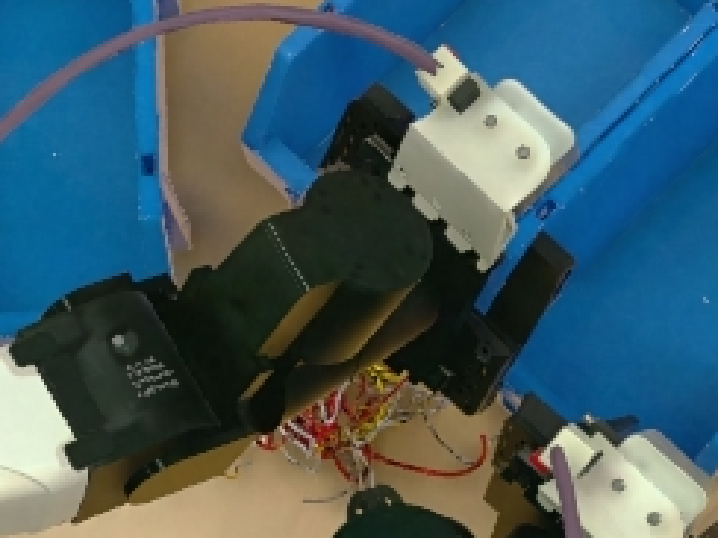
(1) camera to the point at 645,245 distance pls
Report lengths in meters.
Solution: The camera is 1.32 m from the point at 645,245.
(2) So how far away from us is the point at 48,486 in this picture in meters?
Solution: Somewhere near 0.95 m.
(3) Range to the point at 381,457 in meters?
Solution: Around 1.30 m.
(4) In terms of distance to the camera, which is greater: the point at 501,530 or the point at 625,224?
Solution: Probably the point at 625,224.
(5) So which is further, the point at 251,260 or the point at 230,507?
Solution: The point at 230,507 sits farther back.
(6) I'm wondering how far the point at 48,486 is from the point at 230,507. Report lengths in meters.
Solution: roughly 0.36 m
